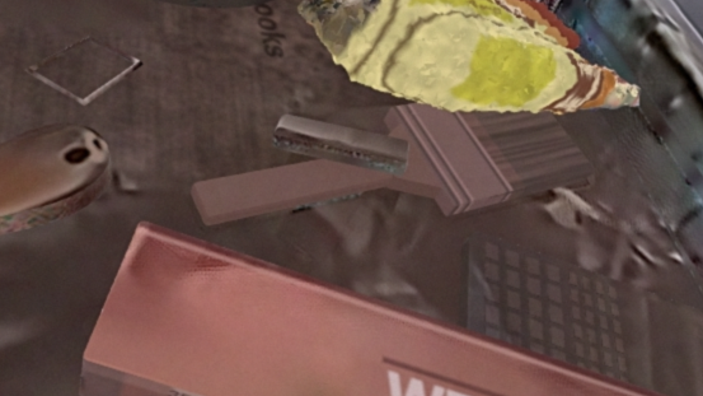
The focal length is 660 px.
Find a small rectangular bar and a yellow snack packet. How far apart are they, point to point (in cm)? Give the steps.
Small rectangular bar: at (322, 147), depth ≈ 34.5 cm
Yellow snack packet: at (440, 15), depth ≈ 37.2 cm
Offset across the image ≈ 10.3 cm
Depth offset = 37.2 - 34.5 = 2.7 cm
Total distance = √(offset across the image² + depth offset²) = √(10.3² + 2.7²) = 10.6 cm
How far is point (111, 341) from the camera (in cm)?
23.1
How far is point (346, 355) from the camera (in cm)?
25.5
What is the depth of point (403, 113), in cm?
38.8
